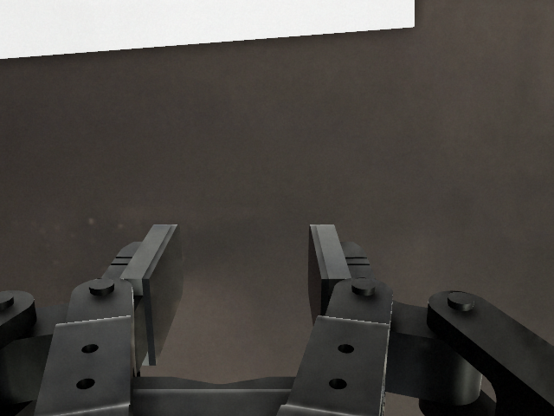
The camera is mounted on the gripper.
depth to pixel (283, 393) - 9 cm
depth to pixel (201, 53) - 33 cm
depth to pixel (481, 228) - 36 cm
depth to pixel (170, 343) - 39 cm
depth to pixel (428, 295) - 38 cm
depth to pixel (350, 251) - 15 cm
